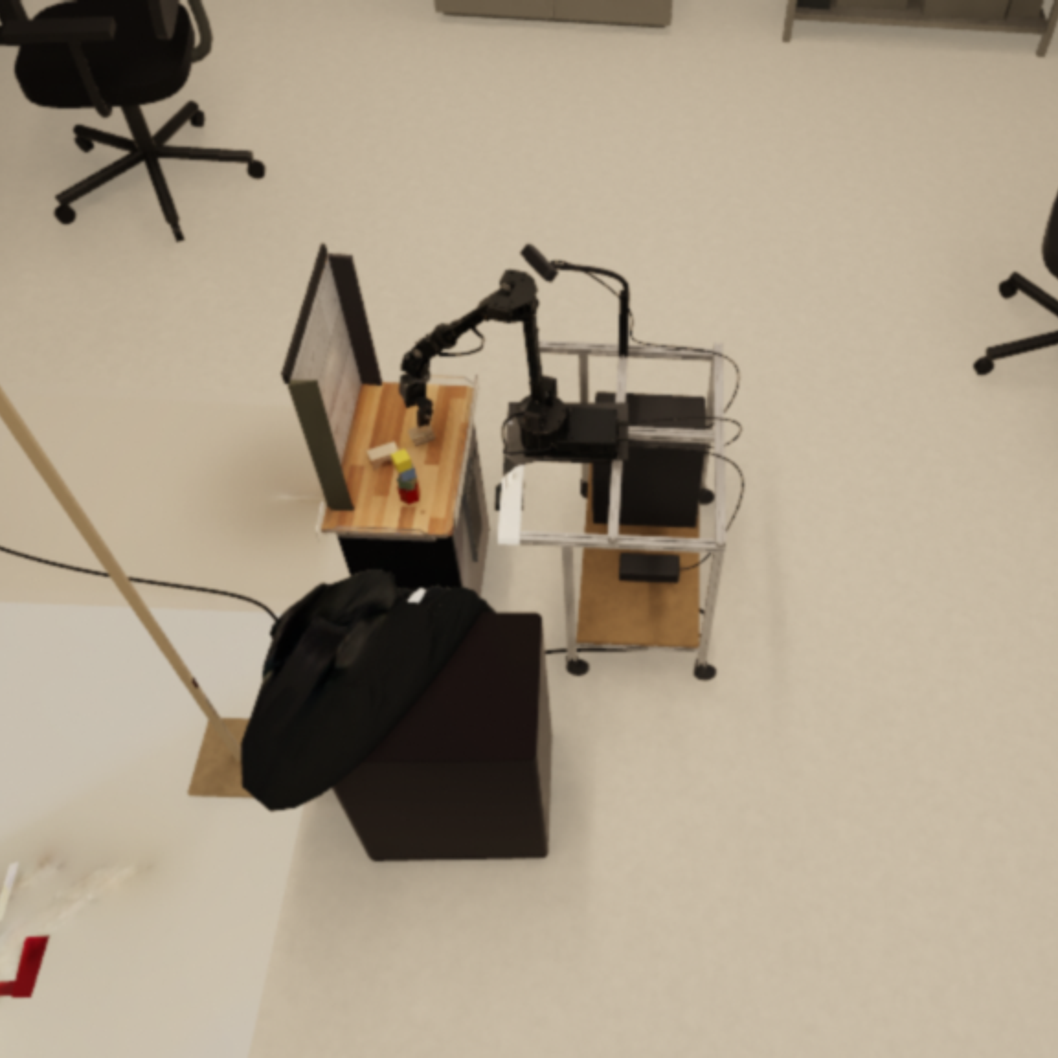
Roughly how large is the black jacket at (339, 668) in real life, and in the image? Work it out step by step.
True span ≈ 43.4 cm
Opposite edges: (242, 782), (408, 589)
Apparent span = √((408 − 242)² + (782 − 589)²) = 255 px
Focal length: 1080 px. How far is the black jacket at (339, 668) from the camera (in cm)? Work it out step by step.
Depth = focal length × true span ÷ apparent span = 1080 × 43.4 ÷ 255 = 183.8 cm
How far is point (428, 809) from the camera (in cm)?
204.4
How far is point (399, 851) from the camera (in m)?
2.230
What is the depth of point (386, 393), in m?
2.321
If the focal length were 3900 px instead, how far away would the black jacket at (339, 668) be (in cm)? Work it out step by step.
Depth = focal length × true span ÷ apparent span = 3900 × 43.4 ÷ 255 = 663.8 cm
